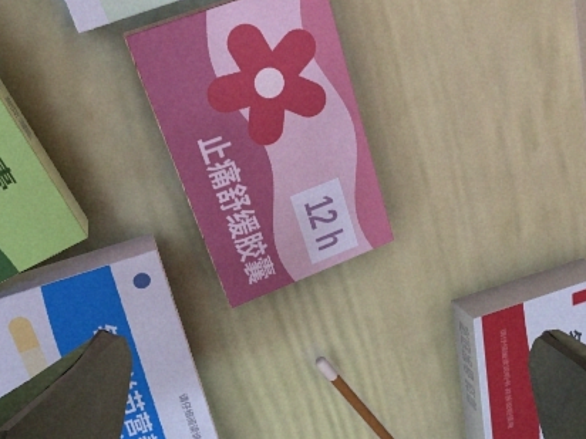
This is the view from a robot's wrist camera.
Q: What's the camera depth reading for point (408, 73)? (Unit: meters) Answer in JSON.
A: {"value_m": 0.269}
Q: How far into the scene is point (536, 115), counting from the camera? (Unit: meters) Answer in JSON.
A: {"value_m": 0.291}
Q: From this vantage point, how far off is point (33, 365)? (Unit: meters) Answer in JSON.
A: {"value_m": 0.244}
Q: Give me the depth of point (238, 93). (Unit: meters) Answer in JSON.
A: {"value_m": 0.233}
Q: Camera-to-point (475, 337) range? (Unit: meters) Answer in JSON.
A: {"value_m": 0.293}
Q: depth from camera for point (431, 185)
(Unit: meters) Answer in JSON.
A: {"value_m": 0.287}
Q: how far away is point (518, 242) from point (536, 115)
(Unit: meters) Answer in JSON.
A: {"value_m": 0.058}
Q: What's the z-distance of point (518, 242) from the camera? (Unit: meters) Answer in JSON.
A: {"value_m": 0.309}
